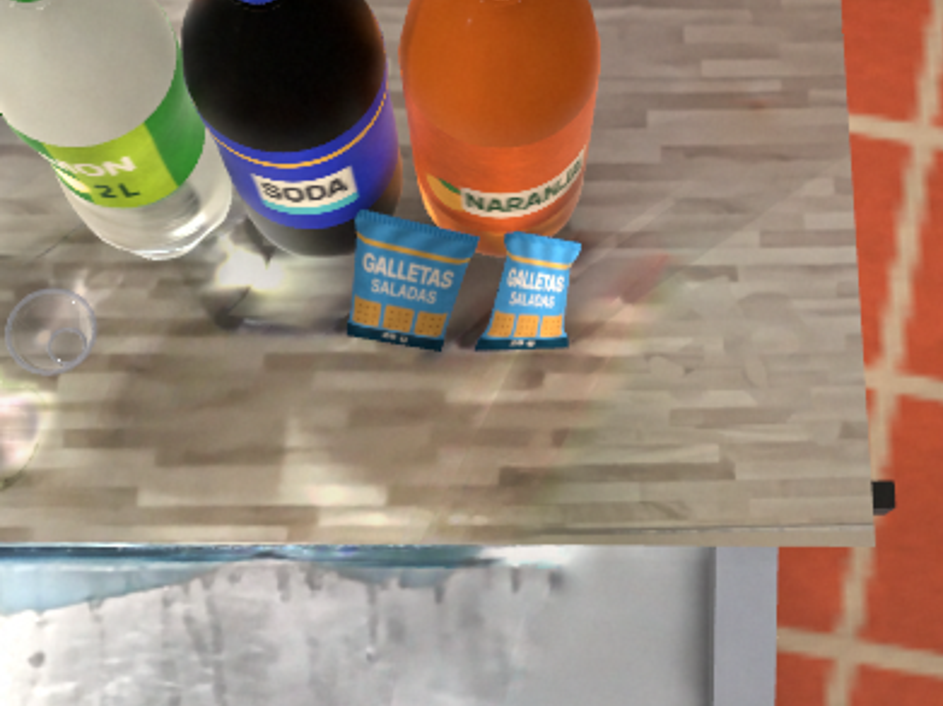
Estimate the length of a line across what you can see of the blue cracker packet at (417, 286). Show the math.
Actual size ≈ 6.2 cm
Endpoints: (354, 272), (457, 296)
Size in pixels = √((457 − 354)² + (296 − 272)²) = 106 px
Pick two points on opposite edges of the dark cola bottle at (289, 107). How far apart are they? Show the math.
Actual size ≈ 9.4 cm
Endpoints: (207, 131), (388, 80)
Size in pixels = √((388 − 207)² + (131 − 80)²) = 188 px
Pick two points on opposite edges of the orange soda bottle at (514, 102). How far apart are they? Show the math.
Actual size ≈ 9.7 cm
Endpoints: (405, 102), (595, 102)
Size in pixels = 595 − 405 = 190 px
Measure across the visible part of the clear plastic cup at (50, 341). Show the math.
Actual size ≈ 5.2 cm
Endpoints: (50, 289), (50, 375)
Size in pixels = 375 − 289 = 86 px
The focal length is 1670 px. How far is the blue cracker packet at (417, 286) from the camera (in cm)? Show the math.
Depth = focal length × actual size / size in pixels = 1670 × 6.2 / 106 = 97.7 cm
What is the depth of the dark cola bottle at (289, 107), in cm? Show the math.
Depth = focal length × actual size / size in pixels = 1670 × 9.4 / 188 = 83.5 cm
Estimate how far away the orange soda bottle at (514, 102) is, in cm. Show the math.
Depth = focal length × actual size / size in pixels = 1670 × 9.7 / 190 = 85.3 cm
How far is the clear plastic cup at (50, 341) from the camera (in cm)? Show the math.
Depth = focal length × actual size / size in pixels = 1670 × 5.2 / 86 = 101.0 cm
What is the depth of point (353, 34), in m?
0.803
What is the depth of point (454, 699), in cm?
110.4
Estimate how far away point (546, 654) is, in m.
1.108
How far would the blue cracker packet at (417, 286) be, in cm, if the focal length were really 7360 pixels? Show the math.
Depth = focal length × actual size / size in pixels = 7360 × 6.2 / 106 = 430.5 cm
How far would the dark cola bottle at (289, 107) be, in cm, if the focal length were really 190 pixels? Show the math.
Depth = focal length × actual size / size in pixels = 190 × 9.4 / 188 = 9.5 cm
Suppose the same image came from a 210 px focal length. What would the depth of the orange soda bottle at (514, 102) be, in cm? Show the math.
Depth = focal length × actual size / size in pixels = 210 × 9.7 / 190 = 10.7 cm
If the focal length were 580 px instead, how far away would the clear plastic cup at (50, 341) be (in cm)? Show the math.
Depth = focal length × actual size / size in pixels = 580 × 5.2 / 86 = 35.1 cm
